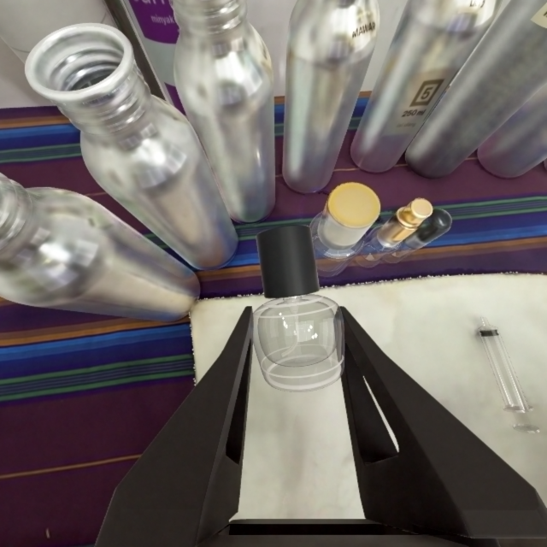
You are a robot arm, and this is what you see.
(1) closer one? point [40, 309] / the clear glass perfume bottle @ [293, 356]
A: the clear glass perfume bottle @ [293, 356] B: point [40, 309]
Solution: A
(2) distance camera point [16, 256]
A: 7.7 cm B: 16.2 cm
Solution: A
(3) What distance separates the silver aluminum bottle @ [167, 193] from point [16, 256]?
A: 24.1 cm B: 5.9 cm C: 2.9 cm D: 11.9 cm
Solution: B
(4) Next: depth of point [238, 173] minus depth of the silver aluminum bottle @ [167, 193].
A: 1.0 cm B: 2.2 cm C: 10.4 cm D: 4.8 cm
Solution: D
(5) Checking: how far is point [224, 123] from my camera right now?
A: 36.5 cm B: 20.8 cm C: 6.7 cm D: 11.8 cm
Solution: D
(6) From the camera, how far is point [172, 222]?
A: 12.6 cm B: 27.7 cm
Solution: A
